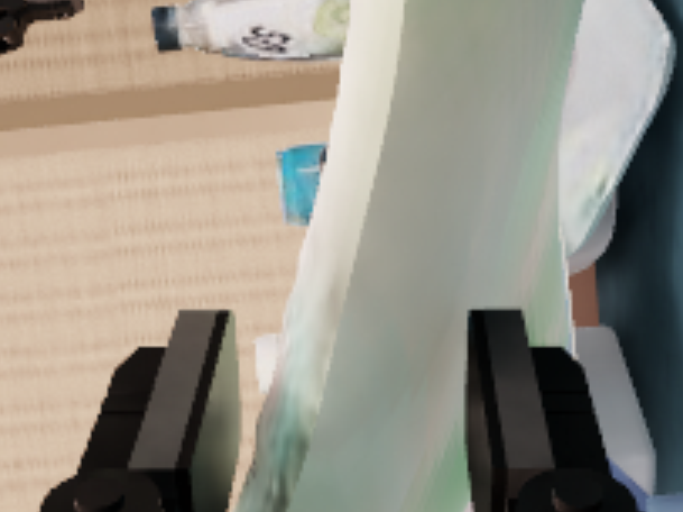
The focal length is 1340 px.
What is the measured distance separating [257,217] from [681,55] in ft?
5.23

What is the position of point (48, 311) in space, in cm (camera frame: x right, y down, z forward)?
(-43.3, 8.2, 199.4)

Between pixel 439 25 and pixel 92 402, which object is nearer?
pixel 439 25

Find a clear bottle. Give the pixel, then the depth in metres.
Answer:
[267, 8], 0.822 metres

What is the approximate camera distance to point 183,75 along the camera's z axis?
2.02 meters

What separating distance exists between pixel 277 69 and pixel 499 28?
1890 mm

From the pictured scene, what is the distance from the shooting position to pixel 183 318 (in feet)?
0.56

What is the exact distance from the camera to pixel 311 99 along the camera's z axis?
2.02m

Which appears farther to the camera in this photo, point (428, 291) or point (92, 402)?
point (92, 402)

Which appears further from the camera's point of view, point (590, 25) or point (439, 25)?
point (590, 25)

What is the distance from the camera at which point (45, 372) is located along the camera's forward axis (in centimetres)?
198.6

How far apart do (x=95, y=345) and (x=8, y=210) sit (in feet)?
0.78

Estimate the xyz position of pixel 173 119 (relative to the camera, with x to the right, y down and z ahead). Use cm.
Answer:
(-25.2, -20.4, 201.9)

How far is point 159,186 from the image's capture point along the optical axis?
2012 millimetres

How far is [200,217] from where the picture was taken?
2008 mm

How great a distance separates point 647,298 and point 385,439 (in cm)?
36.6

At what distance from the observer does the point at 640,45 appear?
1.419 ft

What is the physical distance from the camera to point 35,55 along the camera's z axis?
2.01m
